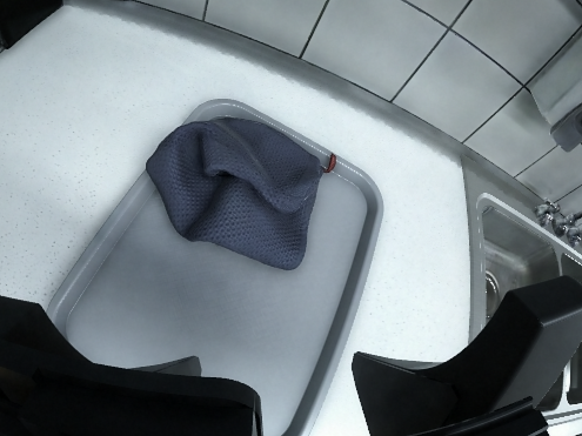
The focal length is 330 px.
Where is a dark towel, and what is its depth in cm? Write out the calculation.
Location: (243, 182)
Edge pixels: (150, 156), (312, 211)
Span in pixels = sqrt((312 - 150)^2 + (211 - 156)^2) = 171 px
Actual span ≈ 21.0 cm
Distance from the camera = focal length * actual span / span in pixels = 330 * 21.0 / 171 = 40.5 cm
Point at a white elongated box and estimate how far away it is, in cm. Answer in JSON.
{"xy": [569, 125], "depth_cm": 36.4}
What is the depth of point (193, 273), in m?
0.347
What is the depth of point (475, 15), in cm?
39.7
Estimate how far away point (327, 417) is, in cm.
30.0
